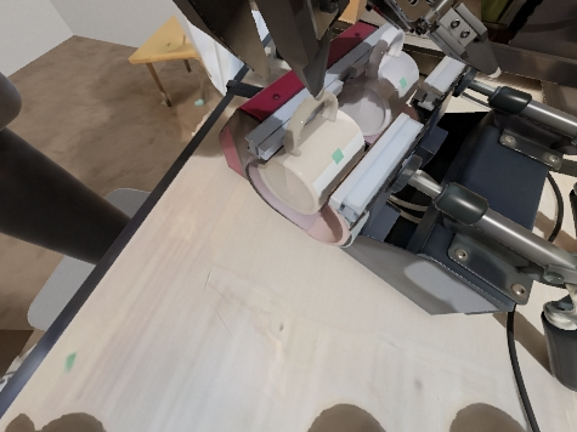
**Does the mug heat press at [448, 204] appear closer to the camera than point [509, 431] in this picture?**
Yes

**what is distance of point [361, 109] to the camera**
29.7cm or so.

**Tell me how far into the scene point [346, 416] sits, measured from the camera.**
It's roughly 24.8cm from the lens.

